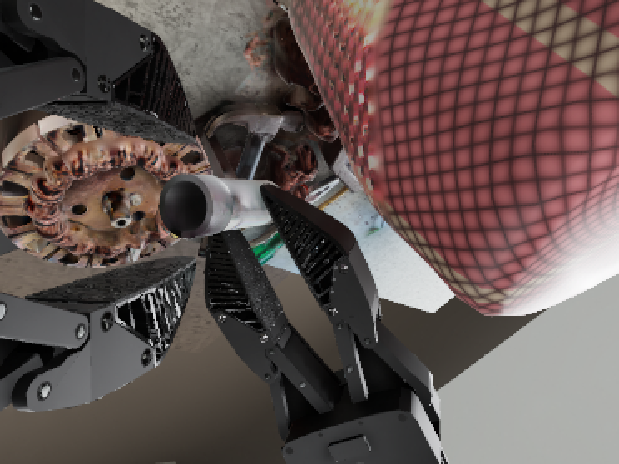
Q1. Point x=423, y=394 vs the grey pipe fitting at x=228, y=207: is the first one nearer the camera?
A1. no

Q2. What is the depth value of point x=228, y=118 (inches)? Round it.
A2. about 18 inches

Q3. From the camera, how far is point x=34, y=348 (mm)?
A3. about 120 millimeters

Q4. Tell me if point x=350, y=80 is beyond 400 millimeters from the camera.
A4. no

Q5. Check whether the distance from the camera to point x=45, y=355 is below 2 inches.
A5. no

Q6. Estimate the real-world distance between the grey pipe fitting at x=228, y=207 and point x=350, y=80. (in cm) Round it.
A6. about 10 centimeters

